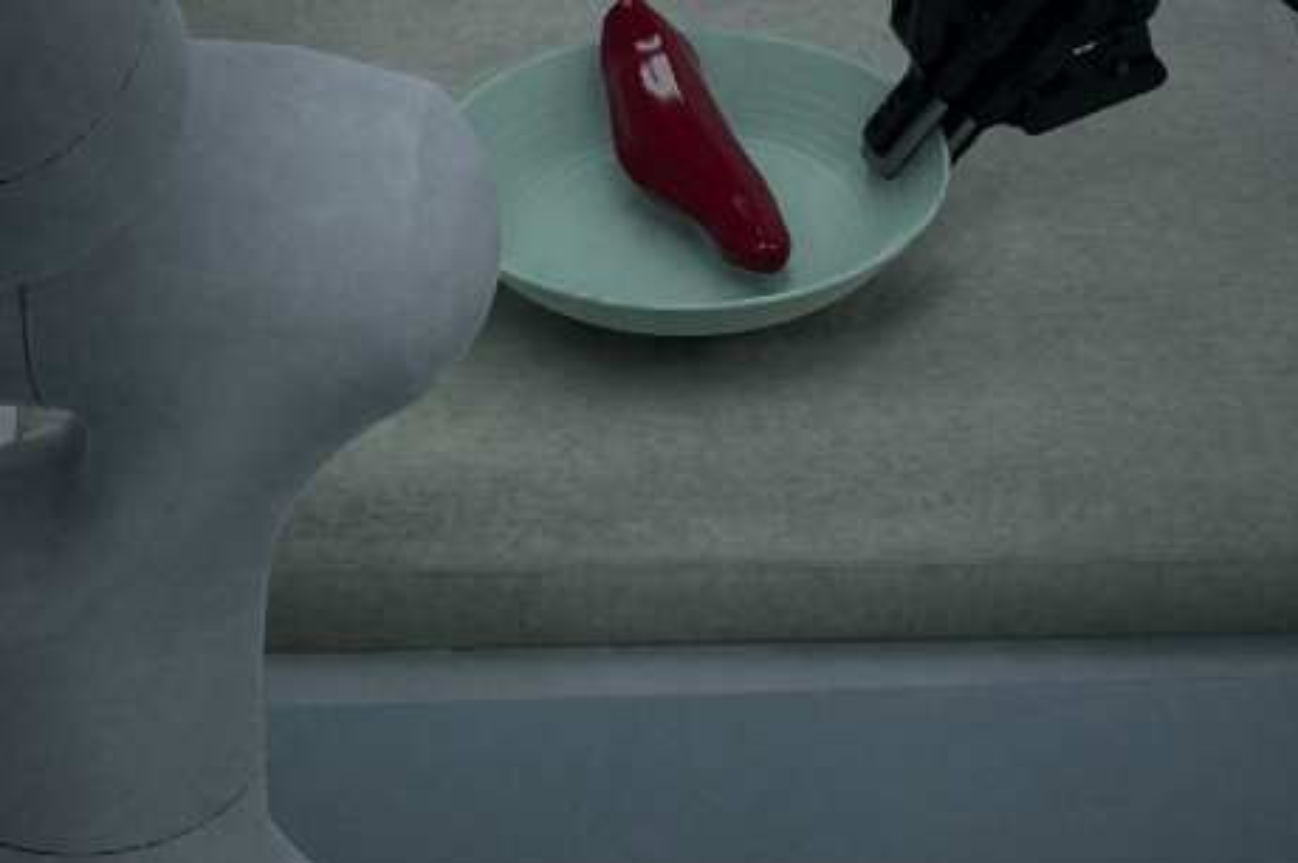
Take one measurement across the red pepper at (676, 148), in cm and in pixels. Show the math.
True size ≈ 4.3 cm
Endpoints: (626, 175), (727, 121)
Apparent size = sqrt((727 - 626)^2 + (175 - 121)^2) = 115 px
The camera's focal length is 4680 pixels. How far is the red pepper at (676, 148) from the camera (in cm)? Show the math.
Depth = focal length * true size / apparent size = 4680 * 4.3 / 115 = 175.0 cm
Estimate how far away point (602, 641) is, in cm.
164.3
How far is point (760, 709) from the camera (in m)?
2.865
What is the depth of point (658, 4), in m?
1.940
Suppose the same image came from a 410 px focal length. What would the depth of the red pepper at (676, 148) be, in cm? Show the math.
Depth = focal length * true size / apparent size = 410 * 4.3 / 115 = 15.3 cm
